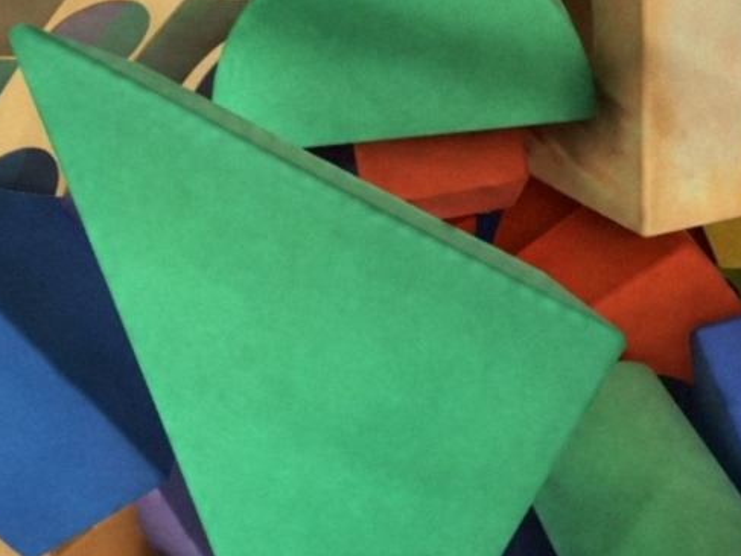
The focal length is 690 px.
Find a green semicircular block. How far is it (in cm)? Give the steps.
Position in the image: (493, 57)
Edge pixels: (228, 35), (562, 1)
Apparent span = sqrt((562 - 228)**2 + (35 - 1)**2) = 336 px
Real span ~ 6.3 cm
Distance from the camera = focal length * real span / apparent span = 690 * 6.3 / 336 = 12.9 cm
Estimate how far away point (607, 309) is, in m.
0.144
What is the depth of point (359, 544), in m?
0.080
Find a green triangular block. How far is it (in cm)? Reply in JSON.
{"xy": [437, 367], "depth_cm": 7.5}
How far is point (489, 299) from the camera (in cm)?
7.4
